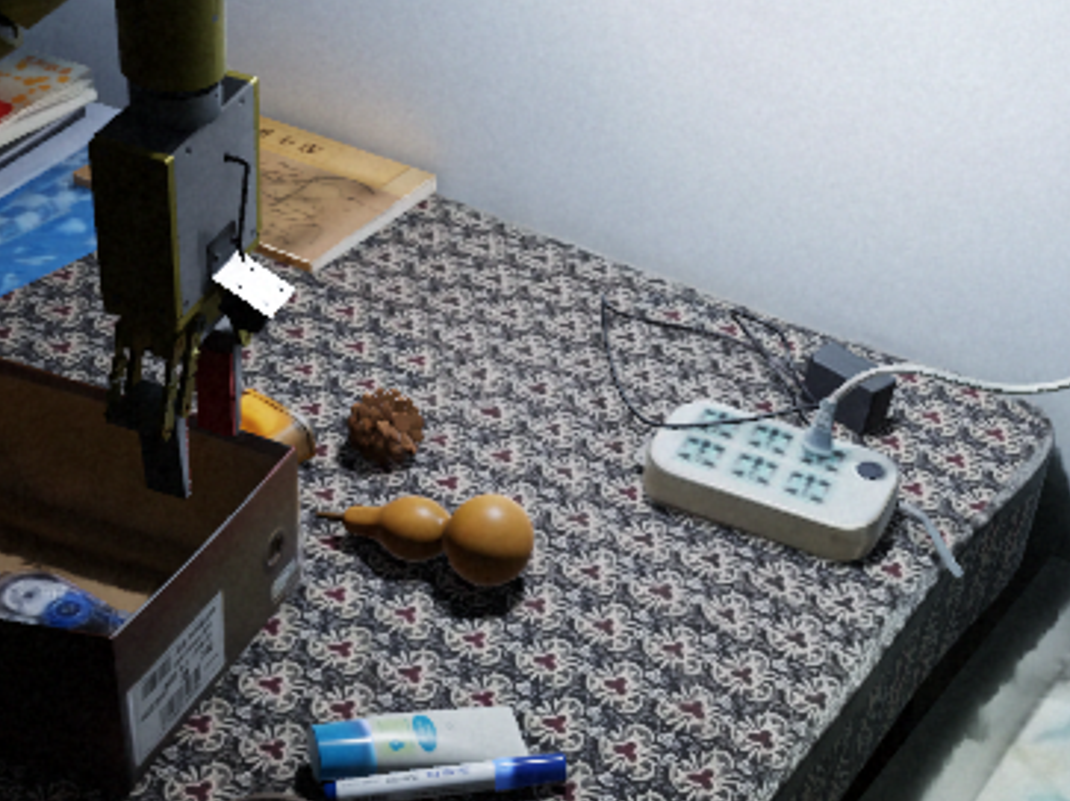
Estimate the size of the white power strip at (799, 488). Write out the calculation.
Physical span ≈ 17.0 cm
Edges: (650, 441), (889, 517)
Span in the image = sqrt((889 - 650)^2 + (517 - 441)^2) = 251 px
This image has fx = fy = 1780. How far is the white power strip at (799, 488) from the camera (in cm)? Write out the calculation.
Distance from the camera = focal length * physical span / span in the image = 1780 * 17.0 / 251 = 120.6 cm
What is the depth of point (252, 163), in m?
0.881
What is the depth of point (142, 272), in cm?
83.7
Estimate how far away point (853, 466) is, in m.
1.206
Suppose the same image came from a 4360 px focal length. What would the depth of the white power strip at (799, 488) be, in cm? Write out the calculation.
Distance from the camera = focal length * physical span / span in the image = 4360 * 17.0 / 251 = 295.3 cm
